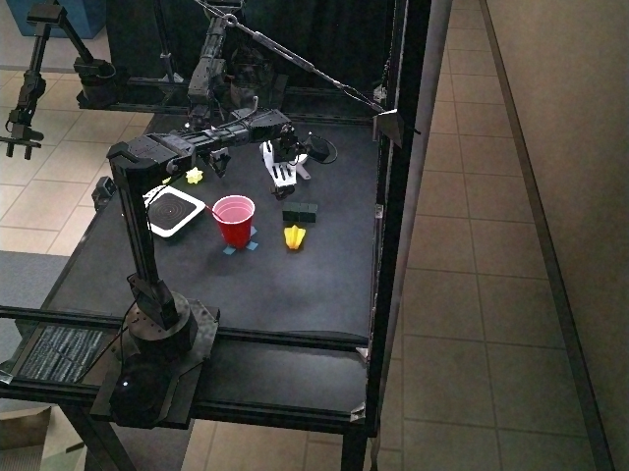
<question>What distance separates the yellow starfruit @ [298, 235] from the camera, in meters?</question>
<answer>About 1.36 m</answer>
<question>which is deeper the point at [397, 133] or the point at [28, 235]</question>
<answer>The point at [28, 235]</answer>
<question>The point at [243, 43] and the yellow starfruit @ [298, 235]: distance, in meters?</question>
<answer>About 0.64 m</answer>
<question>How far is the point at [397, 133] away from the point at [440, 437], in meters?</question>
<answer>About 1.51 m</answer>
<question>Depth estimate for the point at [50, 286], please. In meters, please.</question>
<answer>About 2.27 m</answer>
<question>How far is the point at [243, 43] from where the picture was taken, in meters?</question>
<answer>About 1.61 m</answer>
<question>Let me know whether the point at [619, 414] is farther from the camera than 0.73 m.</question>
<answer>Yes</answer>
